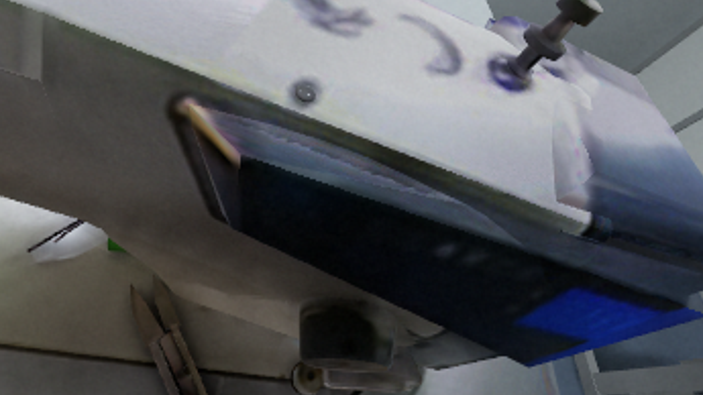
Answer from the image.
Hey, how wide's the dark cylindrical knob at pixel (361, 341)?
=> 1.9 inches
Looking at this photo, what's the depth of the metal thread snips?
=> 9.0 inches
